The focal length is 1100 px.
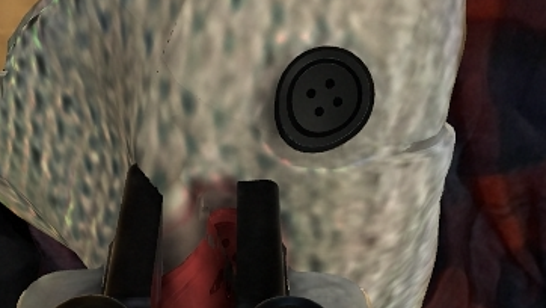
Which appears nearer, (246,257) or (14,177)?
(246,257)

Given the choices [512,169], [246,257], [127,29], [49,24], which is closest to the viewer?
[246,257]

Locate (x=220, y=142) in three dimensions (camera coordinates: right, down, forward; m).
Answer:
(-0.008, -0.002, 0.169)

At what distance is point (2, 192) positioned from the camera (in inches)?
9.55

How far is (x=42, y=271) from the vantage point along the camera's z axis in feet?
1.385

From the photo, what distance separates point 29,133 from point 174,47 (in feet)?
0.207

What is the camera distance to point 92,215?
0.214 m

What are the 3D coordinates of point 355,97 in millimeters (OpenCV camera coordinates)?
(12, -8, 163)

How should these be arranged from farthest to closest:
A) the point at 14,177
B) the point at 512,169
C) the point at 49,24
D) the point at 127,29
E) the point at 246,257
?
the point at 512,169, the point at 14,177, the point at 49,24, the point at 127,29, the point at 246,257

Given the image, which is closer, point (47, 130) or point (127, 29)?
point (127, 29)

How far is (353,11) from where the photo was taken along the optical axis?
165 mm

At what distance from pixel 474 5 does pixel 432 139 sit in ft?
0.467

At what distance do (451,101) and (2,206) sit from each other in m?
0.208

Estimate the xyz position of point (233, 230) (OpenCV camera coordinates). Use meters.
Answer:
(-0.006, 0.012, 0.175)

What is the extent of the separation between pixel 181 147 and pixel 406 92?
0.118 ft

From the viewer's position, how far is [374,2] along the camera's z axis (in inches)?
6.50

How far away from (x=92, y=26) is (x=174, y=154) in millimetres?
34

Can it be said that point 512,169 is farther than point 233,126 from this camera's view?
Yes

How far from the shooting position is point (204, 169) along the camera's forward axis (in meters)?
0.171

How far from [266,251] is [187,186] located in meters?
0.020

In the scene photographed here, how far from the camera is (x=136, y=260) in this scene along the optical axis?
0.154m

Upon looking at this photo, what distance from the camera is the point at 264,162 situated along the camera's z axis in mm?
171

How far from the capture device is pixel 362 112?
162 millimetres
